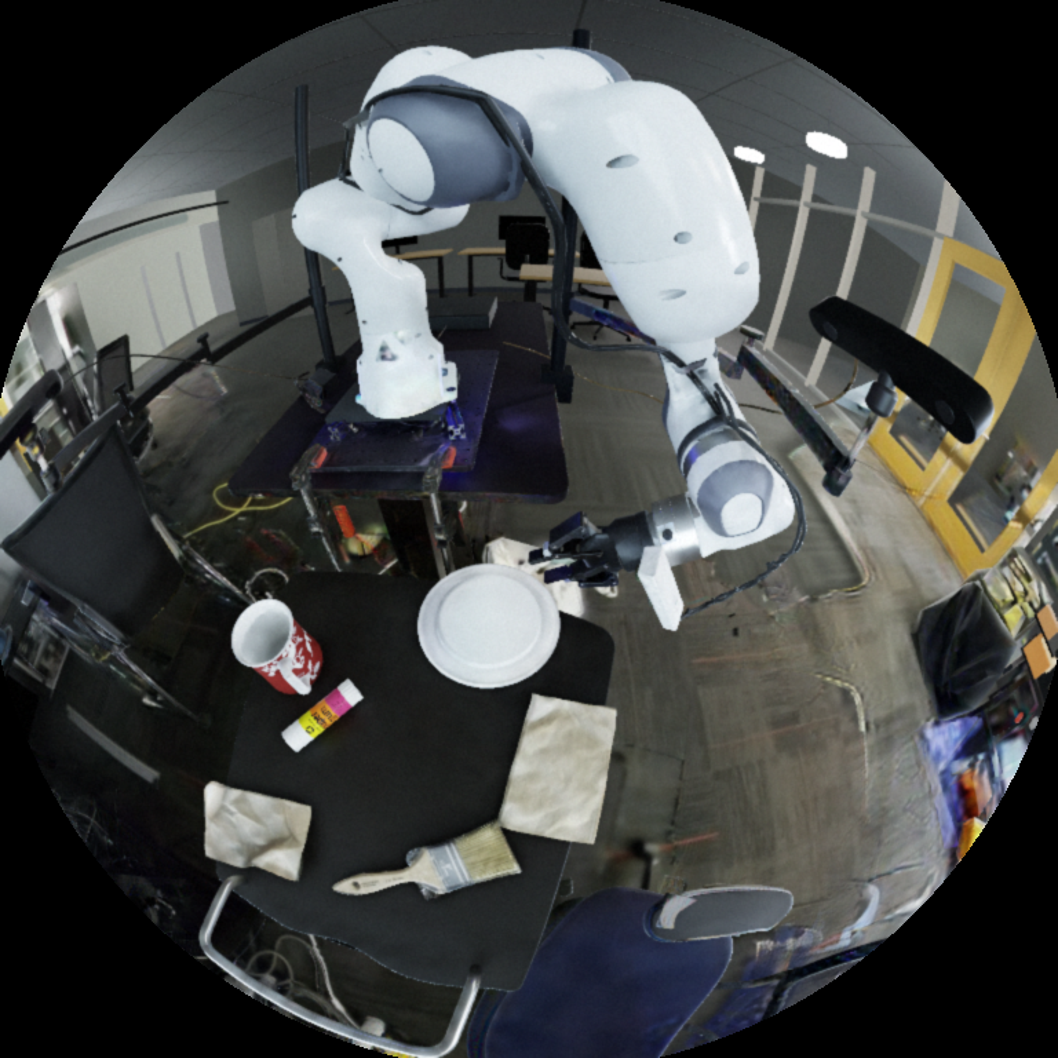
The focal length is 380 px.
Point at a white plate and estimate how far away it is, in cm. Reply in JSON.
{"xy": [464, 620], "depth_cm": 48.1}
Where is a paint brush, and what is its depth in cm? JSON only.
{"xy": [455, 864], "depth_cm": 27.2}
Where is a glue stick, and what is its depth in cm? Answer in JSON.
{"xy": [342, 699], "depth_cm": 37.7}
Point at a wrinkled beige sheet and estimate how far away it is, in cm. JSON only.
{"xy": [274, 830], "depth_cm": 26.3}
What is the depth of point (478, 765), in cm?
36.5
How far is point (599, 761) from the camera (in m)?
0.367
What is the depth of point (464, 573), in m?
0.544
